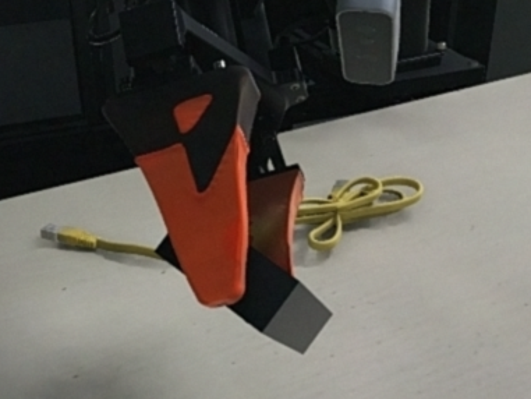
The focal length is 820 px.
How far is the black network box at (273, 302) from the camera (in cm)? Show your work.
Physical size ≈ 2.3 cm
Opposite edges: (255, 328), (293, 276)
Apparent size = √((293 − 255)² + (328 − 276)²) = 64 px
Distance = focal length × physical size ÷ apparent size = 820 × 2.3 ÷ 64 = 29.5 cm
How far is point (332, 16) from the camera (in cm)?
37.4
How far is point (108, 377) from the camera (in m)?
0.427
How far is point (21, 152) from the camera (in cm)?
78.4
